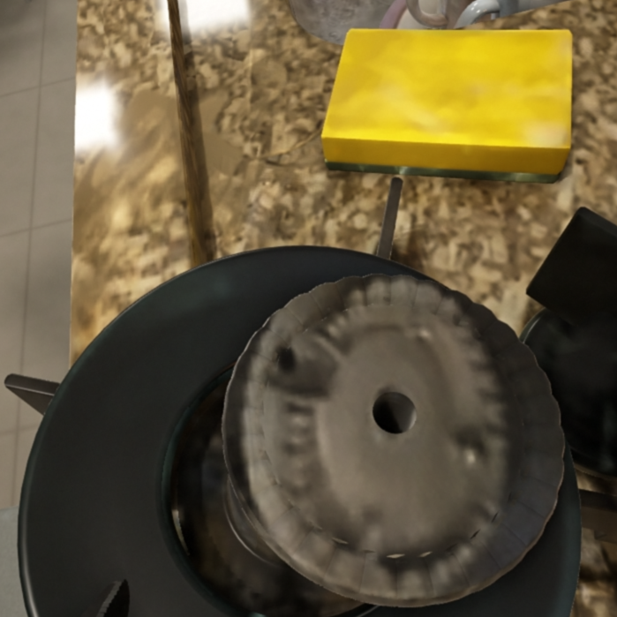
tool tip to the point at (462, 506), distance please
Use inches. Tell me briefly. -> approx 1.0 inches
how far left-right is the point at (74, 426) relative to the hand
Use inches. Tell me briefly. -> 3.0 inches to the left.
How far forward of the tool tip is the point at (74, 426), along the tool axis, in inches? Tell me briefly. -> About 1.9 inches, forward only.
